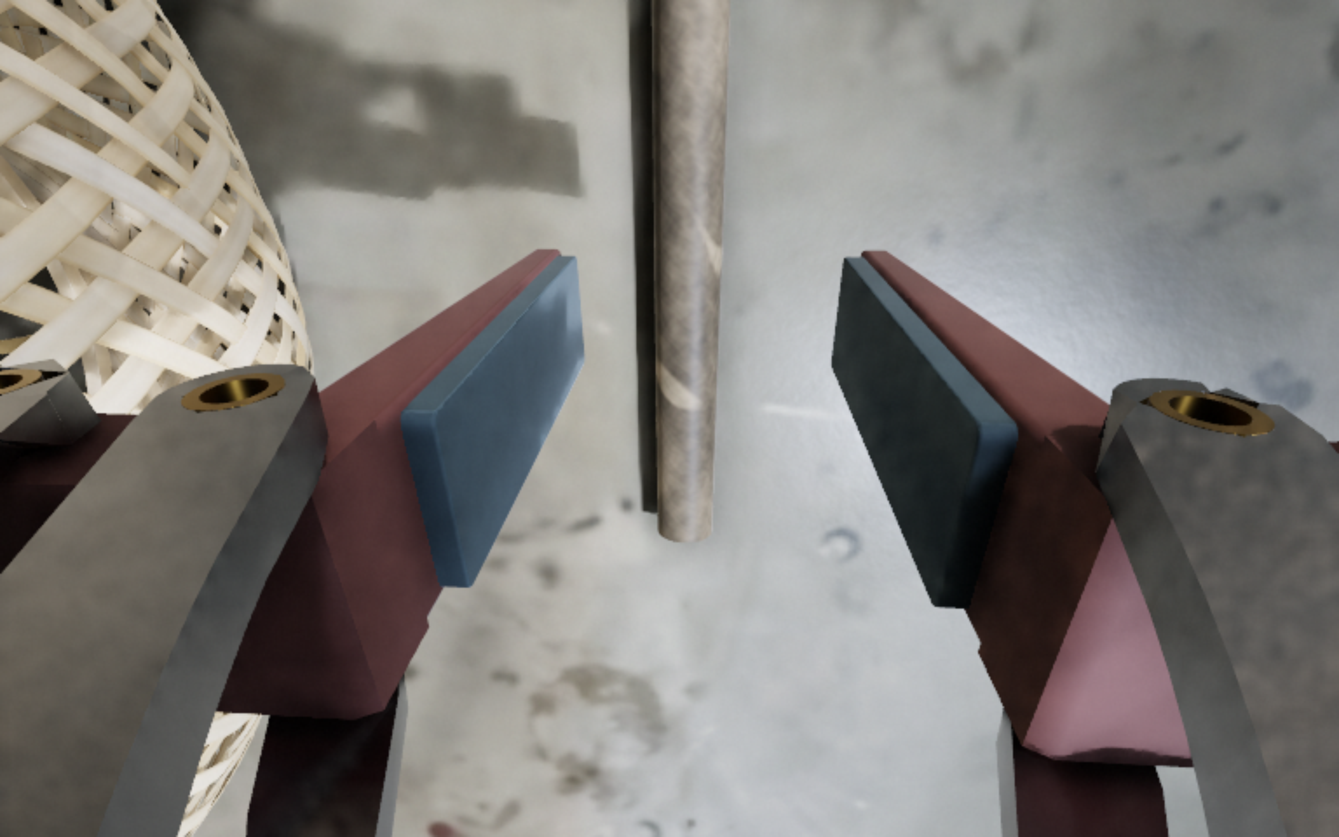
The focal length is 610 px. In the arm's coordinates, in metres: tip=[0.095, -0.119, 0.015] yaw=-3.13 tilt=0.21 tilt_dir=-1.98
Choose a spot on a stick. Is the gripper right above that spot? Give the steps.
Stick: pixel (694, 361)
Where the gripper would land: (685, 275)
Error right in the image ≈ 0.004 m
Error up in the image ≈ -0.029 m
Image right, in the arm's axes = (cos(yaw), sin(yaw)) = (cos(-3.13), sin(-3.13)) = (-1.000, -0.012)
Image up, in the arm's axes = (-sin(yaw), cos(yaw)) = (0.012, -1.000)
Move = error right × image right + error up × image up = 0.004 × (-1.000, -0.012) + (-0.029) × (0.012, -1.000) = (-0.004, 0.029) m
New position = tip + move = (0.095, -0.119) + (-0.004, 0.029) = (0.091, -0.090) m
Length of the move = √((-0.004)² + 0.029²) = 0.029 m
Lined up (within 0.02 m)? 0.029 ≥ 0.02, so no
